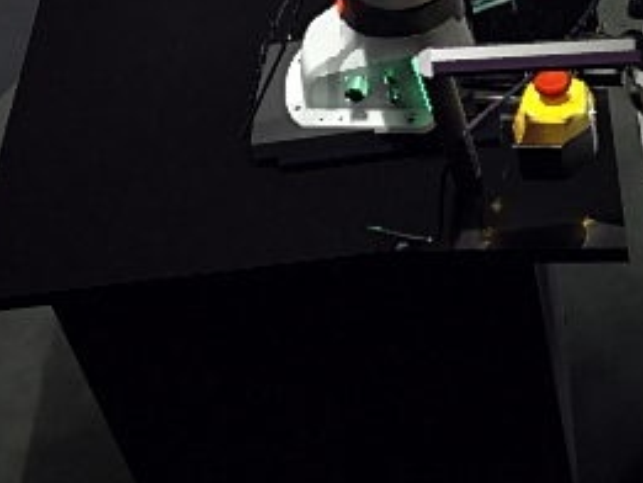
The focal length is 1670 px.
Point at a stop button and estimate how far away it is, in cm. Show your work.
Location: (553, 114)
Endpoints: (512, 125), (595, 125)
Size in the image = 595 − 512 = 83 px
True size ≈ 8.6 cm
Depth = focal length × true size ÷ size in the image = 1670 × 8.6 ÷ 83 = 173.0 cm
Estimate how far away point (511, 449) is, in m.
2.094
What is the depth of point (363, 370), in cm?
198.7
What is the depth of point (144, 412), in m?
2.035
